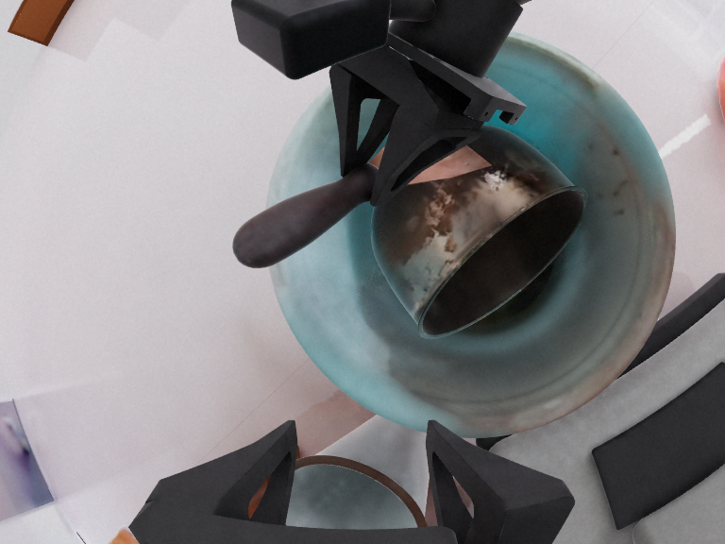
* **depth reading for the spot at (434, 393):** 300 mm
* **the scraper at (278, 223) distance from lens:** 183 mm
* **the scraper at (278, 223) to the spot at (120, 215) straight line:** 1019 mm
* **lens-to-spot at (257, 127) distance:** 689 mm
